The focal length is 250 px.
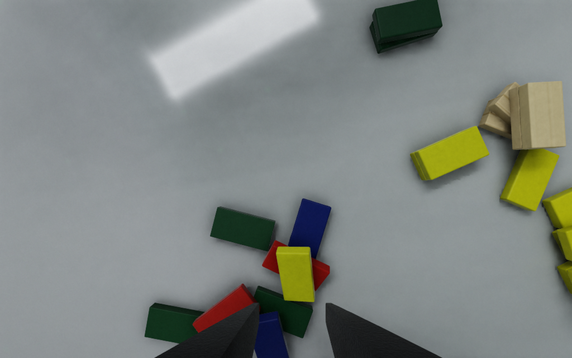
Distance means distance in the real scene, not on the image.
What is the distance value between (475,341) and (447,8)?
24.1cm

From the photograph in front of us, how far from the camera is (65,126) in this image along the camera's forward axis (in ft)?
0.604

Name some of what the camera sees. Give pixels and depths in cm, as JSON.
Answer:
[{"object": "blue domino brick", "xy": [309, 232], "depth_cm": 17.1}, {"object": "green domino brick", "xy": [252, 227], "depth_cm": 17.2}, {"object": "yellow domino brick", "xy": [297, 265], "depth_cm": 15.4}]

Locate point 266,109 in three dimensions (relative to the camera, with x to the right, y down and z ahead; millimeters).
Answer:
(-15, -51, 181)

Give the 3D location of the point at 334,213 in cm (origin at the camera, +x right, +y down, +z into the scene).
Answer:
(3.6, 2.5, 17.8)

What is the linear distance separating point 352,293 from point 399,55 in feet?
0.579

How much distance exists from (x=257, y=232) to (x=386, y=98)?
134 mm

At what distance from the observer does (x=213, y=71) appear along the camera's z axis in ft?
0.597

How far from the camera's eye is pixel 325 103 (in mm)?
180

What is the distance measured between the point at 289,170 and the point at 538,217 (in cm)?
18.1

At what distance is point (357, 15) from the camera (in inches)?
7.09

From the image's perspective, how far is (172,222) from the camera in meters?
0.181

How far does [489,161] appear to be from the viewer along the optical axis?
0.579 ft

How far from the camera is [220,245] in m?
0.180

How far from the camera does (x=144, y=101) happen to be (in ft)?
0.600
